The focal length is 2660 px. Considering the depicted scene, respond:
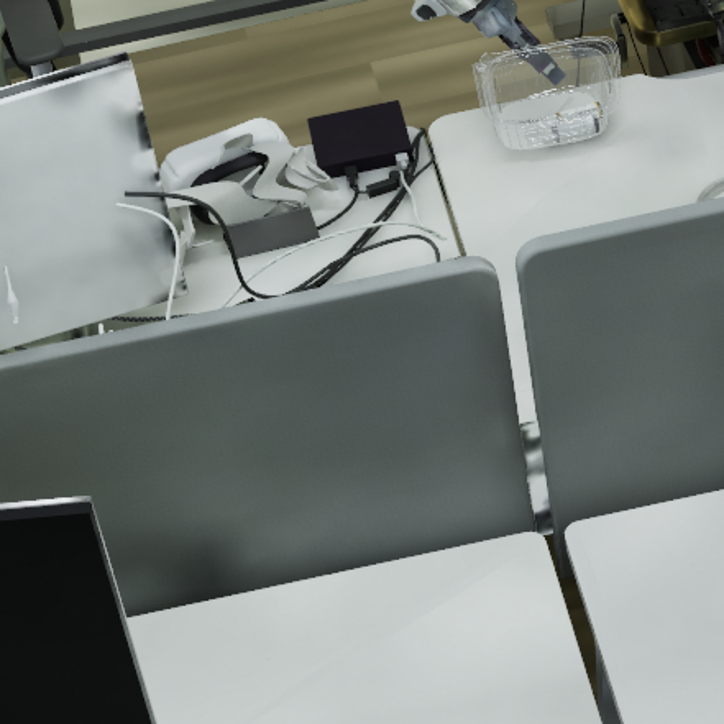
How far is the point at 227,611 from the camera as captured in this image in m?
3.042

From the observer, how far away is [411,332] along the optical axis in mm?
2854

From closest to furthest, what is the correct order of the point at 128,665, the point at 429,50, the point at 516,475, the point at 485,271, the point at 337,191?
the point at 128,665
the point at 485,271
the point at 516,475
the point at 337,191
the point at 429,50

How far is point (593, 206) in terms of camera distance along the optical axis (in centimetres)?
349.7

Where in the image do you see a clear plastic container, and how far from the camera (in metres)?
[555,94], 3.492 metres

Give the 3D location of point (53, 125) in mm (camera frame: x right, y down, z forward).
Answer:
(-363, -278, 3115)

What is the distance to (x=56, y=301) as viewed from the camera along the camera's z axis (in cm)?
327.1

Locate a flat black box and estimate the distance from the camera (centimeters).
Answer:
(342, 143), 363.4 centimeters

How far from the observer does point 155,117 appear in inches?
198.30

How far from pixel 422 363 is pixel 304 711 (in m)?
0.402

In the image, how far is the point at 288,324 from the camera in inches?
111.02

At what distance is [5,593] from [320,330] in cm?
57.6

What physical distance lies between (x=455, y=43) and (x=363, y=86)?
0.676ft

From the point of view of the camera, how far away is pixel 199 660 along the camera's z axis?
117.76 inches

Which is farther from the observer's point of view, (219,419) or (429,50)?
(429,50)

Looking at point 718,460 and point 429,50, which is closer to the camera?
point 718,460

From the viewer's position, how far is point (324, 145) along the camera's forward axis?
3637 mm

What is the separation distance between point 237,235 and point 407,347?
2.275 feet

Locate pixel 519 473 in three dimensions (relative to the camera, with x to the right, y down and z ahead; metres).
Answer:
(0.178, 0.126, 3.014)
